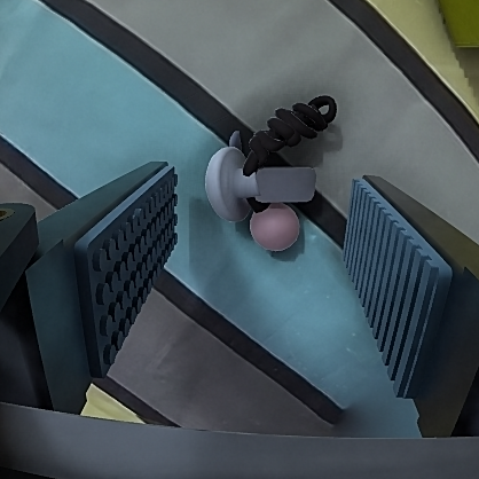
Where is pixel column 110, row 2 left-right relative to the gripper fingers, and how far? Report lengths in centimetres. left 5 centimetres
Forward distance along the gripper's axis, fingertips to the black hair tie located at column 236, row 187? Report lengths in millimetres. 7 millimetres
